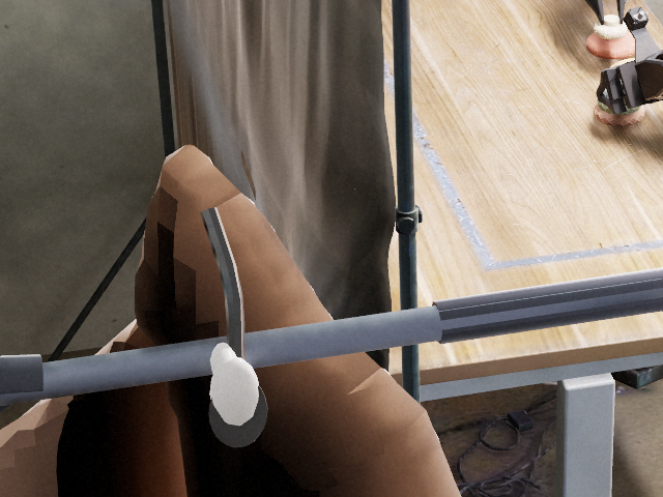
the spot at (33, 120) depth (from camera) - 13.8 feet
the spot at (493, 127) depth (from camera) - 11.1 feet
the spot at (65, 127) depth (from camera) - 13.9 feet
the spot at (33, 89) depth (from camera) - 13.7 feet
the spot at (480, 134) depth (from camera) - 11.0 feet
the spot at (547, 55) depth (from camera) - 11.7 feet
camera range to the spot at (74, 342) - 14.7 feet
